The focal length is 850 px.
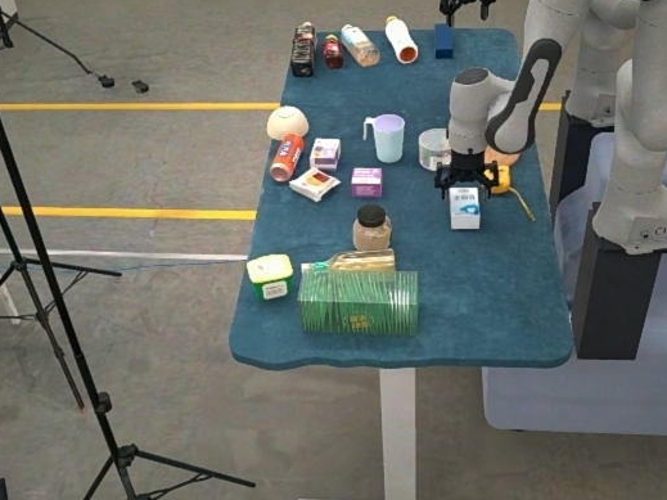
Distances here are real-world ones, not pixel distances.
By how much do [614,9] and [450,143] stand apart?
0.544 metres

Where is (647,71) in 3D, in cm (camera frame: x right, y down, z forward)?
(60.2, -34.3, 164.2)

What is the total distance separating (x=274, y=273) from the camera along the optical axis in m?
1.820

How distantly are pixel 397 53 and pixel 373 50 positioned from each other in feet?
0.243

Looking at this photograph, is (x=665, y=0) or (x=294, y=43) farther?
(x=294, y=43)

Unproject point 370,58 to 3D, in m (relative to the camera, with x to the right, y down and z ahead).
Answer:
(0.113, -0.582, 2.578)

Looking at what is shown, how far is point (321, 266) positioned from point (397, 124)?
1.738 ft

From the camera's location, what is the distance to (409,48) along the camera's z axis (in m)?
2.551

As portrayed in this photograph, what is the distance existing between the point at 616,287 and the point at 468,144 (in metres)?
0.505

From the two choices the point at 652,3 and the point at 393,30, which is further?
the point at 393,30

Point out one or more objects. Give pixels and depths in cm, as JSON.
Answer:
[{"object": "light blue pitcher", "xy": [393, 126], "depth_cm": 221.2}, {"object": "beige bowl", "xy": [285, 117], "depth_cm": 230.5}, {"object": "white milk carton", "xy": [459, 203], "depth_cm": 200.7}, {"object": "orange can", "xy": [289, 156], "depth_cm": 217.6}, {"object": "large dark bottle", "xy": [301, 67], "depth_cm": 253.1}]

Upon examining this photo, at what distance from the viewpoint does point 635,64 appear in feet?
5.448

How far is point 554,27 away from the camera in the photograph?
5.288ft

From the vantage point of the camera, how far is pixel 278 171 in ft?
7.102

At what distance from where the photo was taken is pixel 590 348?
2146mm

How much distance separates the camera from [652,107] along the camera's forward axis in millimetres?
1645

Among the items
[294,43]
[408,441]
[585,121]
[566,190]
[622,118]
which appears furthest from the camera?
[294,43]

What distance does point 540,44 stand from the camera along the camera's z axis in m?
1.616
